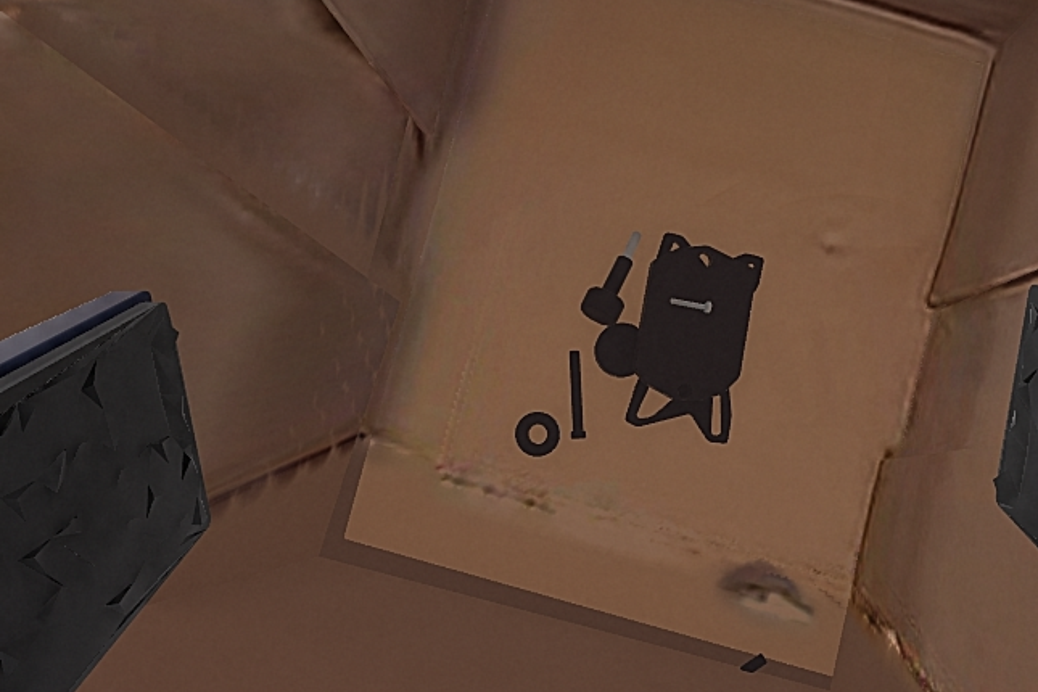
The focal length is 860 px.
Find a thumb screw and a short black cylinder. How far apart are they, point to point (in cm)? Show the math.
Thumb screw: pixel (605, 298), depth ≈ 43.1 cm
Short black cylinder: pixel (618, 356), depth ≈ 44.0 cm
Difference in the image plane ≈ 2.9 cm
Depth difference = 44.0 - 43.1 = 0.9 cm
Total distance = √(difference in the image plane² + depth difference²) = √(2.9² + 0.9²) = 3.0 cm
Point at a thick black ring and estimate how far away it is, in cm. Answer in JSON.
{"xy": [549, 444], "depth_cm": 43.9}
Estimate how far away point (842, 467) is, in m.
0.450
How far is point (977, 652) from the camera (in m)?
0.299
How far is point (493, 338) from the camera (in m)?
0.450
